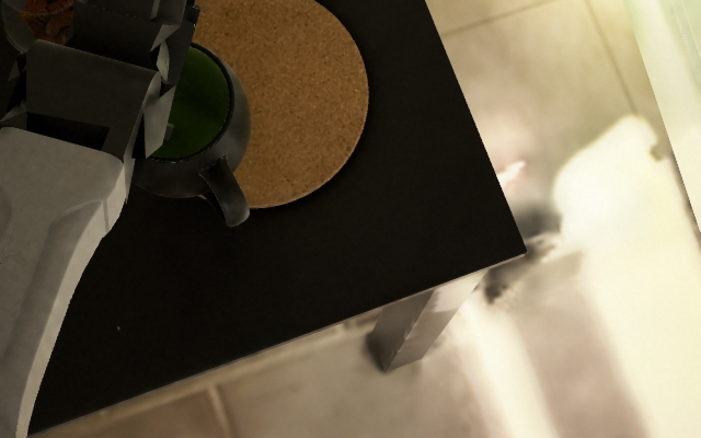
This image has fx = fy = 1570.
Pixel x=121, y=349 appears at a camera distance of 1.20 meters.
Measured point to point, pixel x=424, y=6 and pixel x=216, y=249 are 0.26 meters apart.
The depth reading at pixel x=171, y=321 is 1.21 meters.
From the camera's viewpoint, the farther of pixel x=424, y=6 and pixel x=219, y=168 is pixel x=424, y=6.
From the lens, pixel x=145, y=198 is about 1.22 meters away.
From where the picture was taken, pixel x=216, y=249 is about 1.22 meters away.
